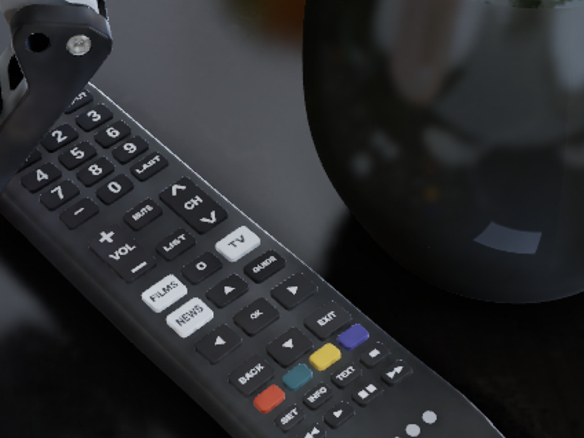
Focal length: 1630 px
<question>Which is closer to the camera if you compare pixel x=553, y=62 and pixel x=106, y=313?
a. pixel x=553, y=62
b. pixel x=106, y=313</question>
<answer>a. pixel x=553, y=62</answer>
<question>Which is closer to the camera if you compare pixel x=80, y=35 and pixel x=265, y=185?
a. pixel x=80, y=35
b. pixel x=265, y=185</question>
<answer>a. pixel x=80, y=35</answer>
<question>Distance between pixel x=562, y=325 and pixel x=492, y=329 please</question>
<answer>1.8 centimetres.</answer>
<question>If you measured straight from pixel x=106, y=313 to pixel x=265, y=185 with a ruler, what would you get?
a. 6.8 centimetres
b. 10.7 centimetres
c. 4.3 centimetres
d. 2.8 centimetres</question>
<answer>a. 6.8 centimetres</answer>
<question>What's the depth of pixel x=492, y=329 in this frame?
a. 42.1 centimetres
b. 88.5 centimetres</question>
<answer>a. 42.1 centimetres</answer>
